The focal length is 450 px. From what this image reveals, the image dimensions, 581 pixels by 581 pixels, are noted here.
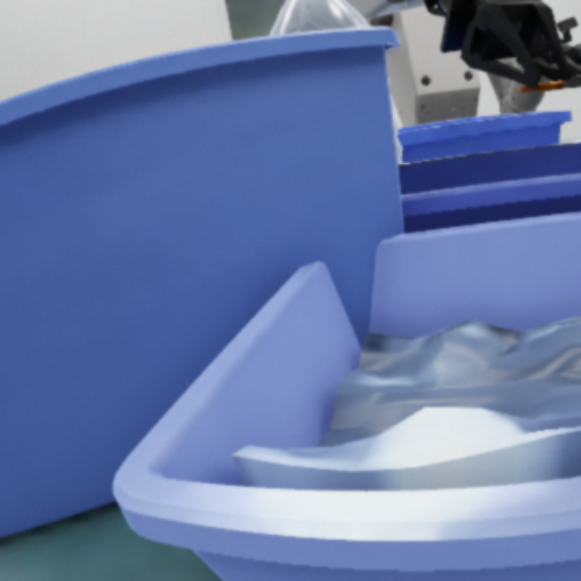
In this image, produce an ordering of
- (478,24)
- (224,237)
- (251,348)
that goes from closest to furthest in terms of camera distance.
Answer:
(251,348), (224,237), (478,24)

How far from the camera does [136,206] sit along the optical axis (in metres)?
0.091

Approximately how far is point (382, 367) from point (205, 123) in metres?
0.068

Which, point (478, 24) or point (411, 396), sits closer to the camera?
point (411, 396)

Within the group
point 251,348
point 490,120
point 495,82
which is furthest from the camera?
point 495,82

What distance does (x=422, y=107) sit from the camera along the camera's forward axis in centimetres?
108.5

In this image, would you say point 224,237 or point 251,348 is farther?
point 224,237

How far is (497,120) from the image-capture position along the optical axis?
395 mm

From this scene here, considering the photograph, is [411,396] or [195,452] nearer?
[195,452]

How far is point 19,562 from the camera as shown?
3.59 inches

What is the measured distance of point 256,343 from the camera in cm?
7.5

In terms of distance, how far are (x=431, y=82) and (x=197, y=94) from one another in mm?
1125

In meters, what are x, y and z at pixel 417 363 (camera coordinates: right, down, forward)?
(0.029, 0.017, 0.100)

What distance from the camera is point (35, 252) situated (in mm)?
86

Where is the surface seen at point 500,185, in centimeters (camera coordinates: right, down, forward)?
(5.4, -2.8, 10.7)

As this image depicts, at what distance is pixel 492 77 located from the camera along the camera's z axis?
48.57 inches

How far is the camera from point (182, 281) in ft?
0.326

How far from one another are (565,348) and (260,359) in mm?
63

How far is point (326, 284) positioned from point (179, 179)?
0.138ft

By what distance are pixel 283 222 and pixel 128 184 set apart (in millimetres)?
36

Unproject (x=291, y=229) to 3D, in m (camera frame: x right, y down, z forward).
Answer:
(0.000, -0.014, 0.105)

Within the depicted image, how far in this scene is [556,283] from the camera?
10.3cm

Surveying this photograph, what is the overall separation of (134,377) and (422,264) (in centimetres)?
7.6
